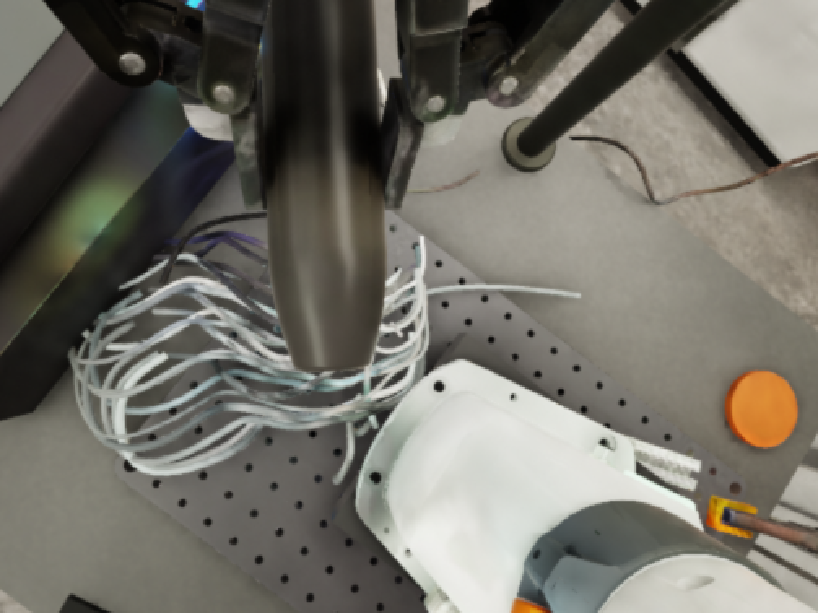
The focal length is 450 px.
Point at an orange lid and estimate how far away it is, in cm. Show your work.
Position in the image: (765, 405)
Edge pixels: (761, 371), (761, 446)
Span in the image = 446 - 371 = 75 px
Actual span ≈ 6.9 cm
Depth = focal length · actual span / span in the image = 450 · 6.9 / 75 = 41.4 cm
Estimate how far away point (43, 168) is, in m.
0.272
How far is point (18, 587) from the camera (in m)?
0.354
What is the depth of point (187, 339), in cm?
38.3
